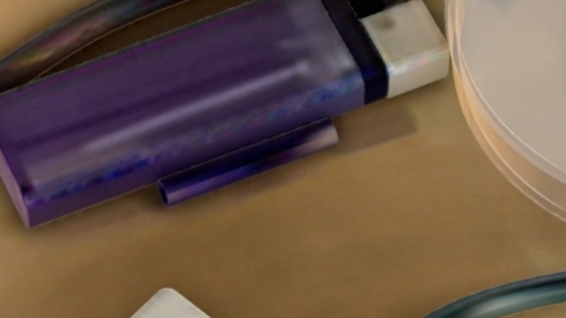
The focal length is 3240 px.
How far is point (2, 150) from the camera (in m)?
0.570
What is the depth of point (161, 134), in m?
0.573
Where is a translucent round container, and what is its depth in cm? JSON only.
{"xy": [543, 192], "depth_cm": 56.0}
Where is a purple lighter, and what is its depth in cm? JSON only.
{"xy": [280, 77], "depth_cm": 58.0}
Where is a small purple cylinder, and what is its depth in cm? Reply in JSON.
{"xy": [267, 148], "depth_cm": 58.0}
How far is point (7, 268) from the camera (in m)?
0.572
